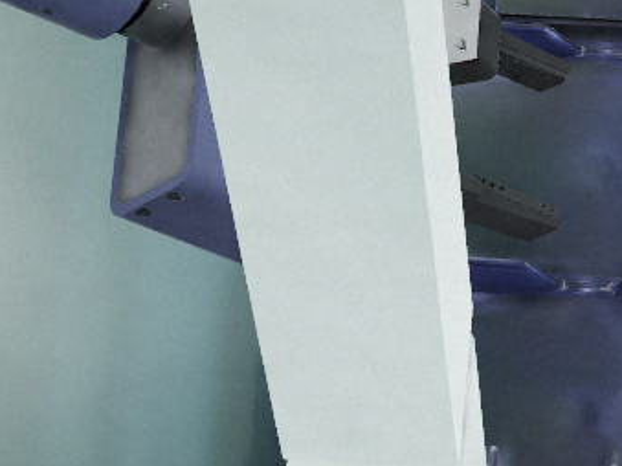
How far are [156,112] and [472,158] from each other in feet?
0.717

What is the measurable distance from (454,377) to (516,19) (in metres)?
0.561

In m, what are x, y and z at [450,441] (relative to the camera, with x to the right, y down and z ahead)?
(0.035, 0.052, 1.171)

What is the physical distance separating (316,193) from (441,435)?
139 mm

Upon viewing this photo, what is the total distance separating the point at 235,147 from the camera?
102.8cm

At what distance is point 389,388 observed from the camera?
1.143 meters

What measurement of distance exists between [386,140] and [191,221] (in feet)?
1.567

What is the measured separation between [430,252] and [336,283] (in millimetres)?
31

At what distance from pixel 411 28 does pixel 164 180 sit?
0.504 metres

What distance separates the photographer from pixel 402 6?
96.0 cm

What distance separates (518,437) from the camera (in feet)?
5.375

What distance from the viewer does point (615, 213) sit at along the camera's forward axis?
167.2cm

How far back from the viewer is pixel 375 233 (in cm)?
106.3

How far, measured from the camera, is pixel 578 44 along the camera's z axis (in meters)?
1.702

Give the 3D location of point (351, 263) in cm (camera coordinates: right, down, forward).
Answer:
(0.9, 0.7, 107.8)

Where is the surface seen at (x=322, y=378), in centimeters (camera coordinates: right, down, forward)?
(0.3, 3.6, 114.2)

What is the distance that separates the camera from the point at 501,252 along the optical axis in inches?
65.70

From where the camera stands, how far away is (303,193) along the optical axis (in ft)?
3.434
